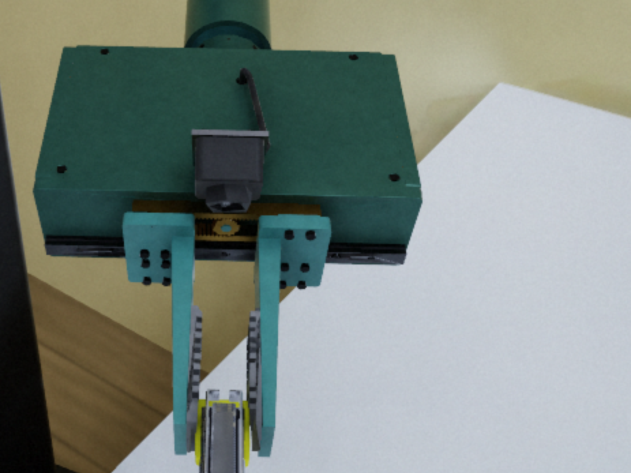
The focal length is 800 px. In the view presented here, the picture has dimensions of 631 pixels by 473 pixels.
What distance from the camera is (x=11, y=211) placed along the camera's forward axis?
0.429 m

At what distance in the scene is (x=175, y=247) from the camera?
0.969 feet

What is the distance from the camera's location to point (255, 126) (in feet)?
1.072

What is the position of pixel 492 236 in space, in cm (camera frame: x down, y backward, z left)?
(-0.1, -70.5, -14.7)

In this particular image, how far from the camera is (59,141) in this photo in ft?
1.014

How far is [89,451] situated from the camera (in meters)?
1.357

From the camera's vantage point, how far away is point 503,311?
628 mm

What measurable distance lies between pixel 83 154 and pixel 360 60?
132 millimetres

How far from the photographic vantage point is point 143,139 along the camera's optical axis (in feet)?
1.033

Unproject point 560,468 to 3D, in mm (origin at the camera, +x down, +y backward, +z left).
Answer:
(140, -516, -146)

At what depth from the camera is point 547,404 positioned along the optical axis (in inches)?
21.93

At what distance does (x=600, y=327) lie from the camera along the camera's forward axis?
625 mm

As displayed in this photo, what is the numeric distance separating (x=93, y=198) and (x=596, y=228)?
53.8 cm

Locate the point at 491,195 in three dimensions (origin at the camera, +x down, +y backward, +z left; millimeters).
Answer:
(-38, -757, -157)
